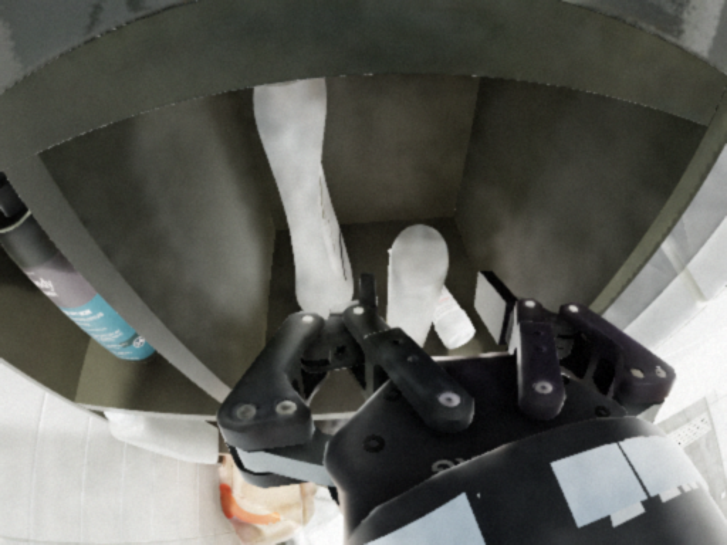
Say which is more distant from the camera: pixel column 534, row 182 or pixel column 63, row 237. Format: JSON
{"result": "pixel column 534, row 182"}
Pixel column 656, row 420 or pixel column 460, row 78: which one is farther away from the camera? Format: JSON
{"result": "pixel column 656, row 420"}
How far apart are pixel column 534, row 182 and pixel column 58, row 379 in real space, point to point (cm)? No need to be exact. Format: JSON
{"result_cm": 42}
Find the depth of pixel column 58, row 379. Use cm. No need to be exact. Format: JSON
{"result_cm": 21}
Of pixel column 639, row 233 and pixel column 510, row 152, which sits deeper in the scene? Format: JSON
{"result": "pixel column 510, row 152"}
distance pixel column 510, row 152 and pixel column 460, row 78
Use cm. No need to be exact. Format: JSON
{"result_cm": 8}
